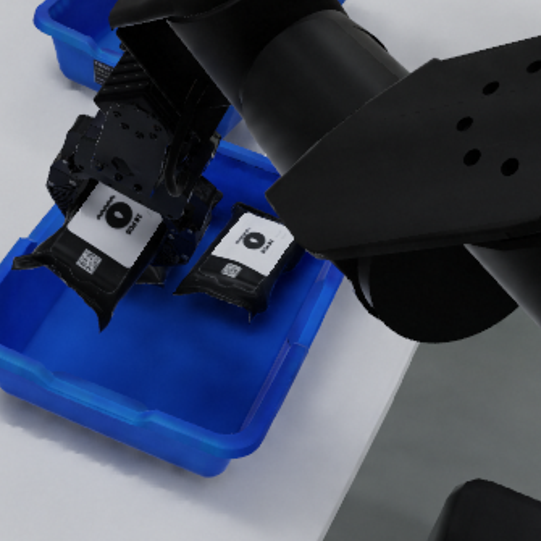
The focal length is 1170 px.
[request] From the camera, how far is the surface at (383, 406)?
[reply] Roughly 37.7 inches
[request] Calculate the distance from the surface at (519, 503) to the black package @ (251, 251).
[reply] Roughly 28.2 inches
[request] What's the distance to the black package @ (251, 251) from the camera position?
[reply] Roughly 39.3 inches
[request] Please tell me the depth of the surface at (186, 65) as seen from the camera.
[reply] Roughly 24.1 inches
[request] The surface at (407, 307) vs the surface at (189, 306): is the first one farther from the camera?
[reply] No
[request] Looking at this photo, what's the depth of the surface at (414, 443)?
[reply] Roughly 75.1 inches
